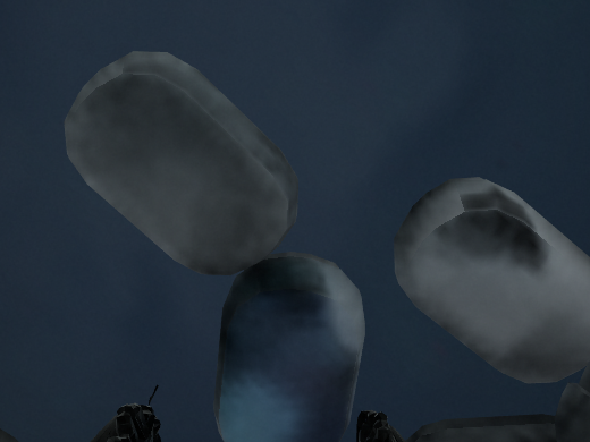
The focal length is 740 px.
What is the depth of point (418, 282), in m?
0.096
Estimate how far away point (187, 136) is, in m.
0.090
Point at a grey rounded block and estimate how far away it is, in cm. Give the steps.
Position in the image: (162, 129)
Edges: (91, 77), (272, 251)
Size in pixels = √((272 − 91)² + (251 − 77)²) = 251 px
Physical size ≈ 3.2 cm
Depth = focal length × physical size / size in pixels = 740 × 3.2 / 251 = 9.4 cm
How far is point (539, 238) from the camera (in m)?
0.095
